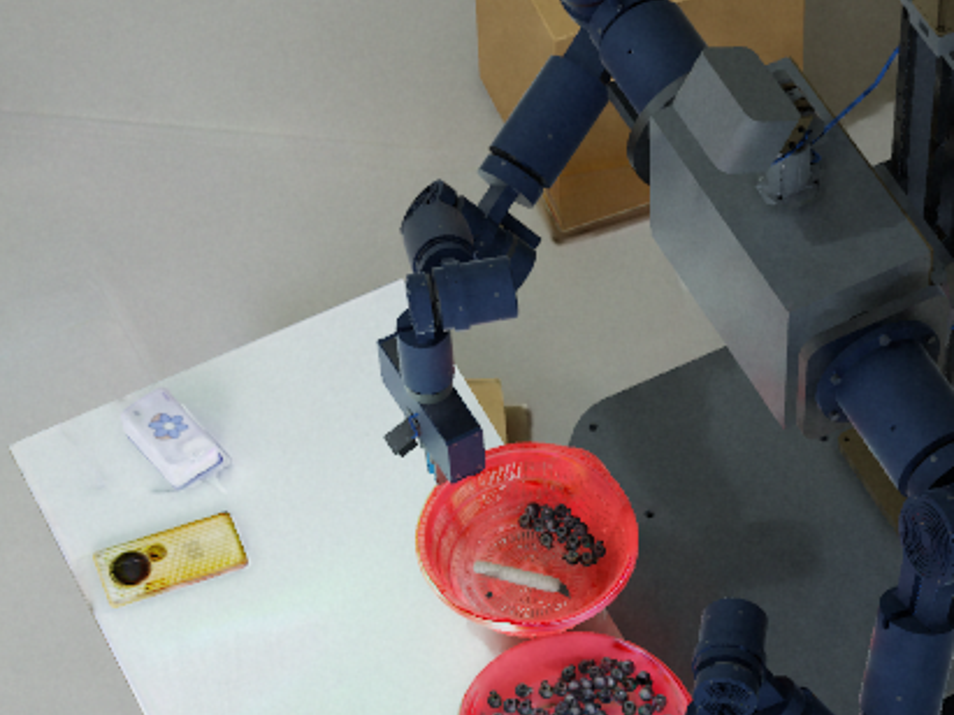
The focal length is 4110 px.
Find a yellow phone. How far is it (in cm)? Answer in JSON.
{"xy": [149, 576], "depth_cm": 462.4}
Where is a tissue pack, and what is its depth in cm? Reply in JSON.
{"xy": [193, 460], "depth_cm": 466.9}
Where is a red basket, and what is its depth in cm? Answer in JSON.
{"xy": [439, 528], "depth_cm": 457.5}
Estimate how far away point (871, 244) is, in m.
4.123
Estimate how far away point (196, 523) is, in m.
4.661
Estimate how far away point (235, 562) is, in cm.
462.4
